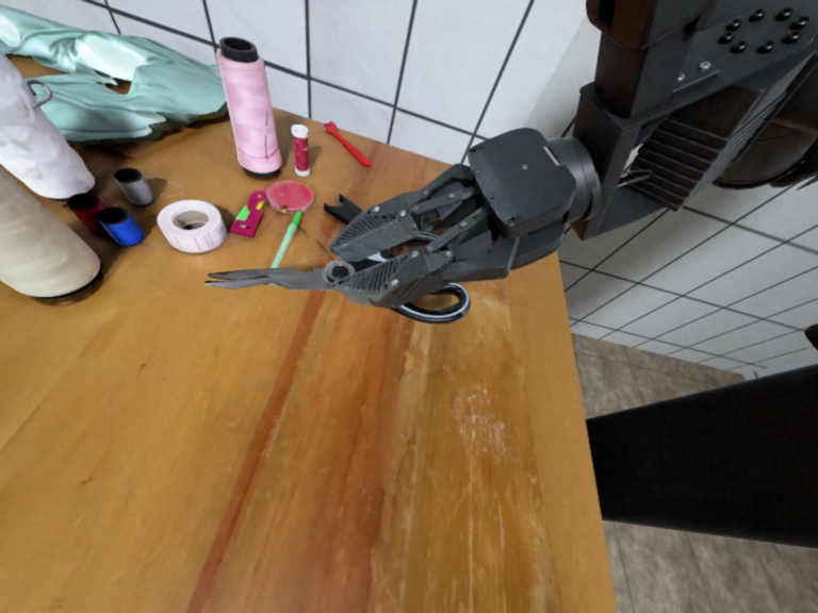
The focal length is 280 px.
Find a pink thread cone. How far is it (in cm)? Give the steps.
Pixel: (235, 59)
Endpoints: (229, 110), (270, 102)
Size in pixels = √((270 − 229)² + (110 − 102)²) = 42 px
Real size ≈ 4.5 cm
Distance from the camera = focal length × real size / size in pixels = 280 × 4.5 / 42 = 30.0 cm
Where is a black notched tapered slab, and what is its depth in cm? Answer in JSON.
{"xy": [343, 215], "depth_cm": 36.1}
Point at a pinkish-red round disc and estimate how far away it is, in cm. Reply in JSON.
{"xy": [287, 191], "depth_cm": 36.1}
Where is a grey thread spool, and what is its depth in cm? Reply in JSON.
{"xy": [140, 194], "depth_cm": 29.6}
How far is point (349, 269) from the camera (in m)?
0.236
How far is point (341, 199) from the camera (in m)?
0.379
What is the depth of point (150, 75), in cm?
35.3
